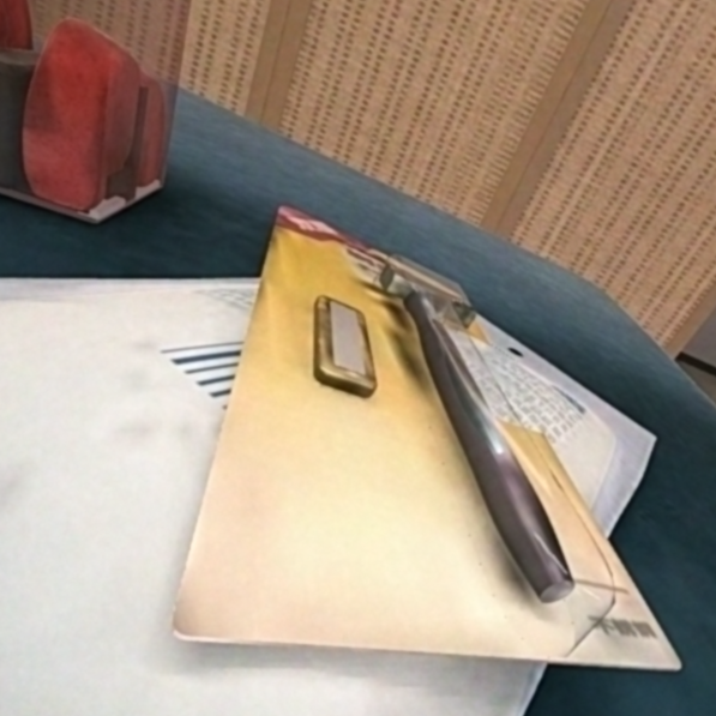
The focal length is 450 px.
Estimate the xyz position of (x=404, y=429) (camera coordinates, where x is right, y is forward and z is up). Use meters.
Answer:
(0.013, 0.104, -0.017)

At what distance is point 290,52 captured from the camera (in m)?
0.834

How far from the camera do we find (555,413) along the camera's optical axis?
14.8cm

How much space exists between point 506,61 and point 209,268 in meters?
0.810

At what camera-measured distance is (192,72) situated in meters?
0.906

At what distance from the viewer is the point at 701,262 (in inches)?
31.66

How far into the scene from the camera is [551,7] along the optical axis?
2.336 feet

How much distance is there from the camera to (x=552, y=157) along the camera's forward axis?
806 mm

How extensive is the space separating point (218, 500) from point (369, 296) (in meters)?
0.109

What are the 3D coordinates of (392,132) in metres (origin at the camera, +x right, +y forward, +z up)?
(0.080, 0.855, 0.434)

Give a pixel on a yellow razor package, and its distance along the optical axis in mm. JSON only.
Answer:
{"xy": [366, 385], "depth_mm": 105}

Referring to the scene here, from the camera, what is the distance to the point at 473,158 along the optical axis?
0.842m

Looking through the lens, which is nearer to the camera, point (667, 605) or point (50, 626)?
point (50, 626)

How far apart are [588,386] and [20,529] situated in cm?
26.0

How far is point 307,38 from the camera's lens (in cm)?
82.2

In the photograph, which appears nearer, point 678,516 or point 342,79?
point 678,516

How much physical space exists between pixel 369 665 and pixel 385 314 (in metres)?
0.111

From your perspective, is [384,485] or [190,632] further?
[384,485]
